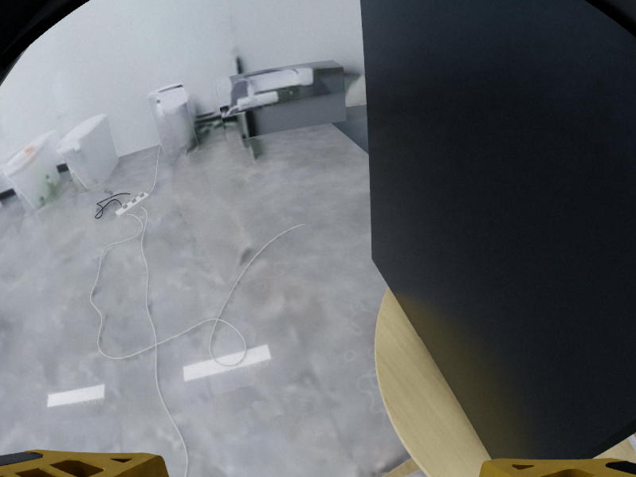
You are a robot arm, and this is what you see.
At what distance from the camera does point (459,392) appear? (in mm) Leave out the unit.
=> 330
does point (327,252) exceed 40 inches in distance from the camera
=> yes
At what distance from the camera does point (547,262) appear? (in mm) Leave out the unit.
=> 170
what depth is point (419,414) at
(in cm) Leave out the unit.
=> 34.9
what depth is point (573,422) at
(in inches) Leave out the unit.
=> 6.2
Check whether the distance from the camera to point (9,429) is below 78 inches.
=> yes
